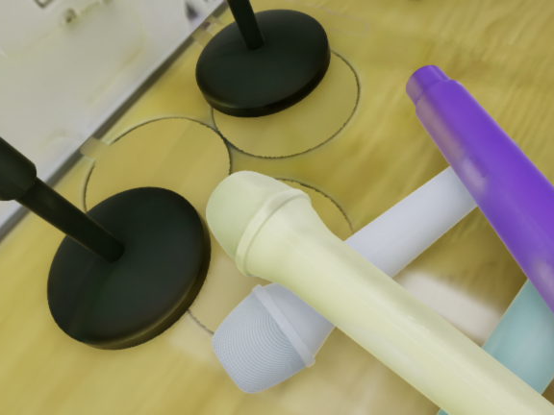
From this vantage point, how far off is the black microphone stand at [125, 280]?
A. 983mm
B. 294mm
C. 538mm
B

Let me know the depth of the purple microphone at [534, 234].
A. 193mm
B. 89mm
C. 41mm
A

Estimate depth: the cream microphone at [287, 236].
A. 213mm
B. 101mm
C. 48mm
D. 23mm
A

